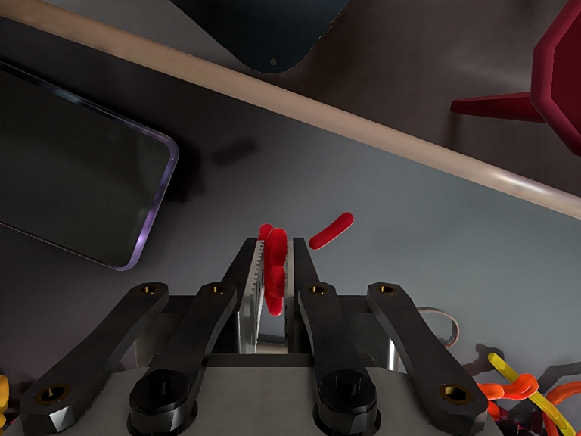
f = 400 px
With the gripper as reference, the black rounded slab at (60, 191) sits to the left.
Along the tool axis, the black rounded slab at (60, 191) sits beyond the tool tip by 4.3 cm.
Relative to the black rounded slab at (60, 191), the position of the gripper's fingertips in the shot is lower.
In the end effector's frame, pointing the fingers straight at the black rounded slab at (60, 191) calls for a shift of 11.6 cm left and 2.4 cm up.
